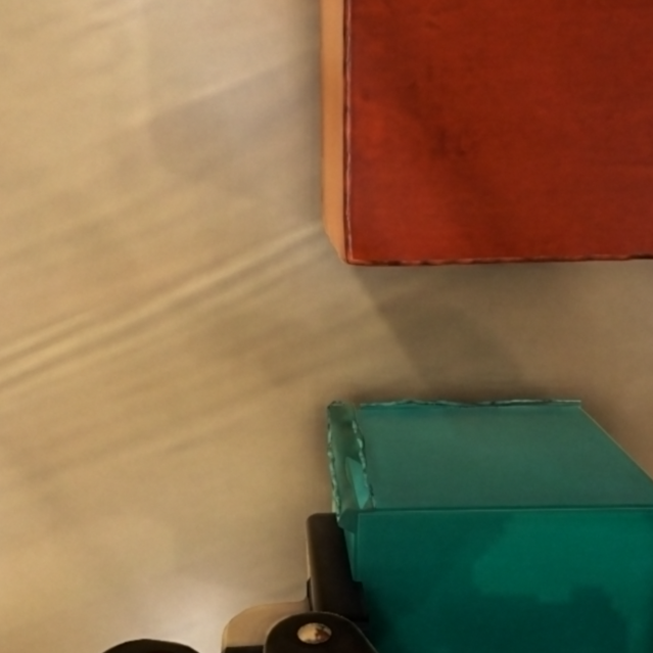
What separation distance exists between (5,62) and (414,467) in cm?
9.5

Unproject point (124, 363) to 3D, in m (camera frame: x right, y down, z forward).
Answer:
(-0.037, 0.007, 0.176)

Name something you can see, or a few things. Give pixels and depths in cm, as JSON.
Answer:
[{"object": "green block", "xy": [492, 525], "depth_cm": 13.1}]

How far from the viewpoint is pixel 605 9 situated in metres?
0.12

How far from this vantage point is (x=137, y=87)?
166 mm

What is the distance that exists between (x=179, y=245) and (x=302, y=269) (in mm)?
22

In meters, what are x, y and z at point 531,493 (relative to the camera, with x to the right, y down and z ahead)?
(0.029, 0.023, 0.136)

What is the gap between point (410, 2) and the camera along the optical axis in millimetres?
118

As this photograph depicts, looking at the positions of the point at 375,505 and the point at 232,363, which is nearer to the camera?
the point at 375,505

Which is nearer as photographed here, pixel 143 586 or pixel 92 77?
pixel 92 77

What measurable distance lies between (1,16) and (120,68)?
0.02m

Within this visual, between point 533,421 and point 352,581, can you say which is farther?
point 533,421

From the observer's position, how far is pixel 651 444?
186mm

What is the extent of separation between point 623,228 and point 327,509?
84 millimetres

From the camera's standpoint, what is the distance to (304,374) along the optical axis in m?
0.18

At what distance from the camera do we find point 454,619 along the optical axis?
0.13 metres

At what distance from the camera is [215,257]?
0.568 feet

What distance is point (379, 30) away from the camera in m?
0.12
